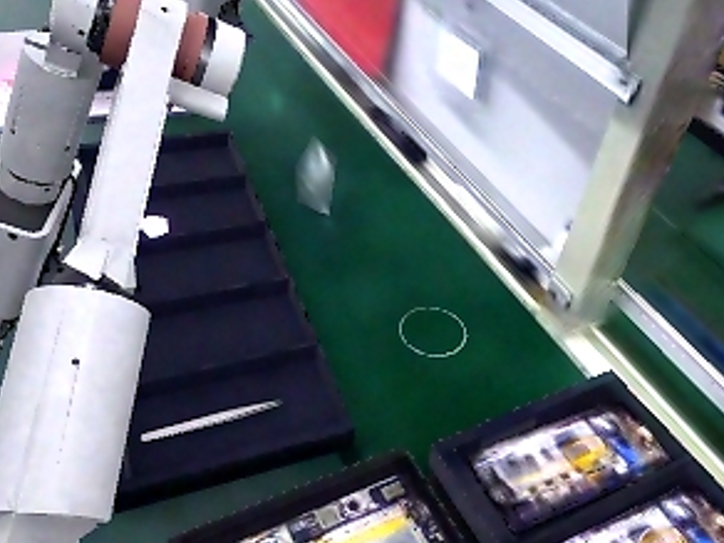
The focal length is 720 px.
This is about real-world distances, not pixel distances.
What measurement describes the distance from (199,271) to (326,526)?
0.32 metres

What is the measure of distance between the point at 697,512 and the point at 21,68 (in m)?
0.54

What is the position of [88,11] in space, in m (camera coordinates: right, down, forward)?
(-0.134, -0.129, 0.386)

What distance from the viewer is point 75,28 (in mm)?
389

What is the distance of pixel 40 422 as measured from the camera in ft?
1.01

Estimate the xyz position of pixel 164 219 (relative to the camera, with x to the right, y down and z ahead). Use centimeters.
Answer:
(-20.9, -5.5, 81.8)

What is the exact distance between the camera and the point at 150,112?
0.38 meters

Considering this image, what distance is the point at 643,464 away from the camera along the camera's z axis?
55.8cm

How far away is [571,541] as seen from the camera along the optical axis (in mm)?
506

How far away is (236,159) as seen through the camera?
0.91m

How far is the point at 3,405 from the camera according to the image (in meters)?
0.32

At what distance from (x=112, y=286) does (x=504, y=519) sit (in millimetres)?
323

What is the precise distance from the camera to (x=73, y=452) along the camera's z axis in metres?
0.31

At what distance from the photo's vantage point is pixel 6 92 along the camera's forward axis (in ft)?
3.35

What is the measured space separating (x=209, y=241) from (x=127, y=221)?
0.43m

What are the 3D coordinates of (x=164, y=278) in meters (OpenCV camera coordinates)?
(-0.192, 0.009, 0.748)
